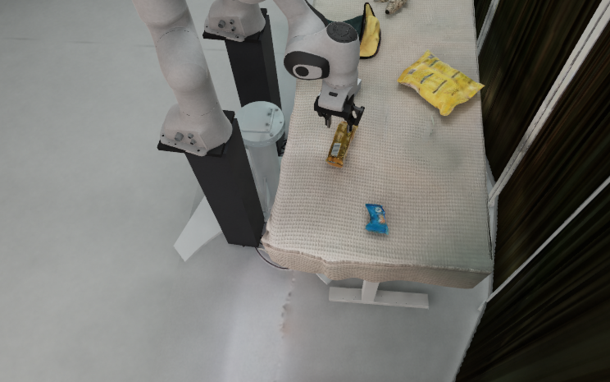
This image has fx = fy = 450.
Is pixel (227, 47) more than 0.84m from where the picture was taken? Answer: Yes.
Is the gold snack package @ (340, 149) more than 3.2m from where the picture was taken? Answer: No.
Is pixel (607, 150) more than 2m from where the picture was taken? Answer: No.
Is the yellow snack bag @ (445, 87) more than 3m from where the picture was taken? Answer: No.
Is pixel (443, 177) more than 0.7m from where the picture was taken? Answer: Yes.
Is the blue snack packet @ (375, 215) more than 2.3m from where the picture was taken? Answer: No.
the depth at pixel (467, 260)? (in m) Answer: 1.16m.
